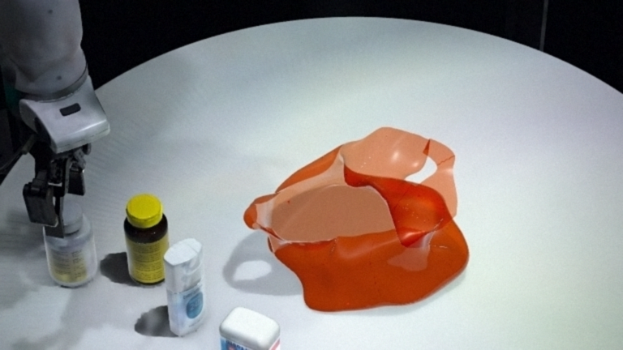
> distance from camera to the orange plastic bag at (380, 217) (metres)? No need to be exact.
I'd estimate 2.2 m.
> Please give distance of the orange plastic bag at (380, 217) from the white bottle at (79, 249). In metres, please. No need to be exact.
Best guess: 0.4 m.
> What is the distance between the camera and the white bottle at (79, 249) (metres)? No need to be exact.
It's 2.1 m away.
> is the camera less than 4 m away from the deodorant container at (181, 323)
Answer yes or no.
yes
> Distance of the point at (589, 275) from the lens (metres)? No need to be exact.
It's roughly 2.1 m from the lens.
